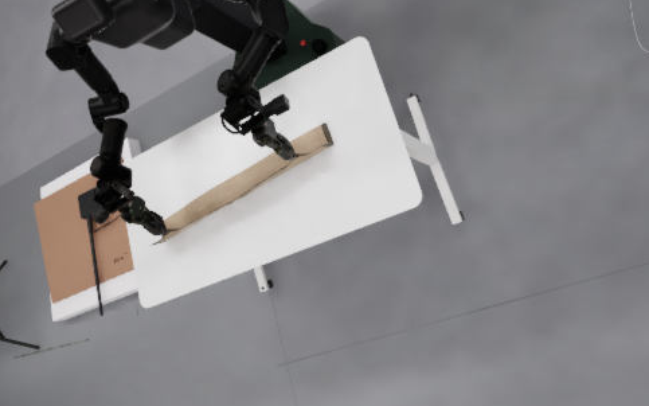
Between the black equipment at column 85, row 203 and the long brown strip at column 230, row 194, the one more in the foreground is the long brown strip.
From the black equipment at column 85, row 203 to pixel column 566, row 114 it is 2.64 m.
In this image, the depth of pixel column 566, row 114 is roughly 2.20 m.
